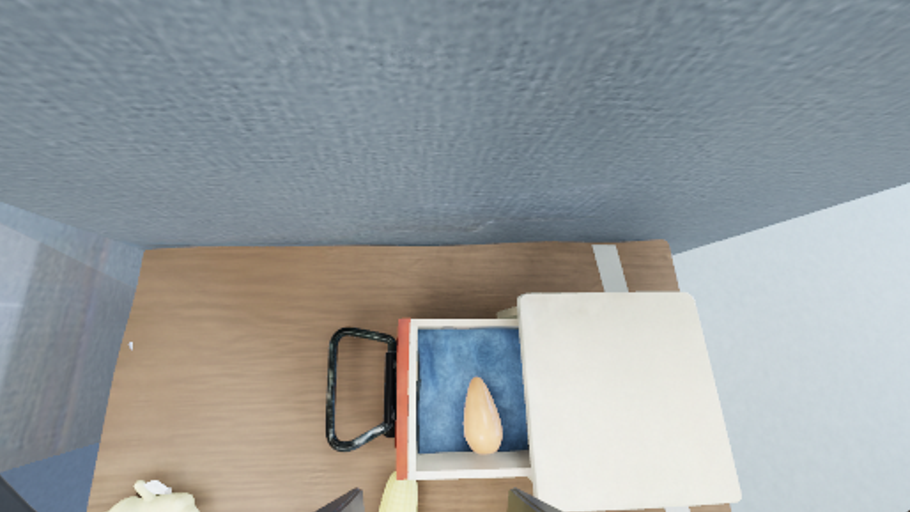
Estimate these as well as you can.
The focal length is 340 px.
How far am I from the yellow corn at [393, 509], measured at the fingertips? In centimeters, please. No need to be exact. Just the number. 23
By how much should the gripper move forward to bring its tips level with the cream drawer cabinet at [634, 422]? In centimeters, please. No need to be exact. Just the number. 13
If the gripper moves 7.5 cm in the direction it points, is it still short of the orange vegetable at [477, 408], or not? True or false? True.
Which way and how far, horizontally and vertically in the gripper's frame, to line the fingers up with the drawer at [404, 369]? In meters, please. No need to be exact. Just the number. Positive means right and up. (-0.02, -0.06)
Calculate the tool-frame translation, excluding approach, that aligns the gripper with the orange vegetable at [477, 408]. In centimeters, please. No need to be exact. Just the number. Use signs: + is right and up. (4, -9)
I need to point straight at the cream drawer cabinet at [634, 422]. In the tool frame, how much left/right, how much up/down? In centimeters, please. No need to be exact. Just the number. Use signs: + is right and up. (15, -9)
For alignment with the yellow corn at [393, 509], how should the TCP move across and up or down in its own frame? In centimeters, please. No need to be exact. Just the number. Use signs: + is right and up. (-3, -19)
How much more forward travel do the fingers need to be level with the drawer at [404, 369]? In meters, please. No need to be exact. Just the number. 0.15
